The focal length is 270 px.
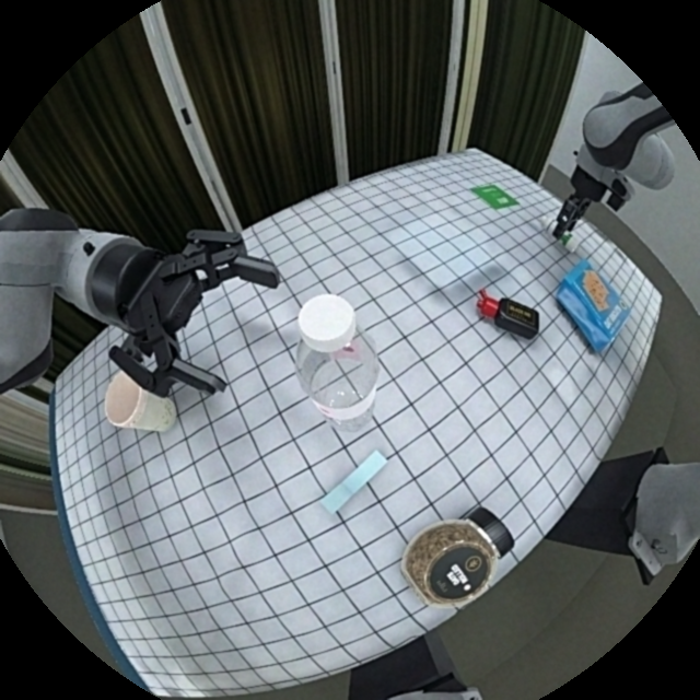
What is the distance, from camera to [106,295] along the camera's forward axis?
0.16 meters

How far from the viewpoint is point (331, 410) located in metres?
0.21

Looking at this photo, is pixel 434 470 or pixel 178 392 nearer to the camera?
pixel 434 470

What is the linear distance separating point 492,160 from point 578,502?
0.91 meters

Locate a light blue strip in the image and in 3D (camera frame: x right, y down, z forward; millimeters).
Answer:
(363, 477), at (16, 144, 288)

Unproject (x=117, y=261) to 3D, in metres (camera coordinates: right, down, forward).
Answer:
(-0.191, -0.072, 0.160)

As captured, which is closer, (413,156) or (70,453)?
(70,453)

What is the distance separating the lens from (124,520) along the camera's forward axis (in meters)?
0.26

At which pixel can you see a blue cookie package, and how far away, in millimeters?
(595, 305), 321 millimeters

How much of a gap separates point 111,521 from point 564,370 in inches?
29.69

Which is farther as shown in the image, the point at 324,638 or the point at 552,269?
the point at 552,269

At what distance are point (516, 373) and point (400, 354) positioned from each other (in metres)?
0.17

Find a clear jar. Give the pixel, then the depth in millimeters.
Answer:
(463, 557), 187 millimeters

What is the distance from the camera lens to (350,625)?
0.21m

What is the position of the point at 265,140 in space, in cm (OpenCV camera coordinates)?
(-26.5, -65.6, 65.4)

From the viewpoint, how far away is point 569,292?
1.136 feet

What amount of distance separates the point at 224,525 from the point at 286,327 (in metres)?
0.28

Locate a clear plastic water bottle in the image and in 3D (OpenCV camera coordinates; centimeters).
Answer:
(331, 389), at (-1.1, 2.5, 16.8)

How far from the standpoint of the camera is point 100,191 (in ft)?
1.45

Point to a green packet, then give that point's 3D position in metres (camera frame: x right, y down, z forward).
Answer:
[497, 198], at (0.341, -0.351, 0.504)

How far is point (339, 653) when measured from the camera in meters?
0.19

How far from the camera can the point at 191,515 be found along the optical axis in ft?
0.89
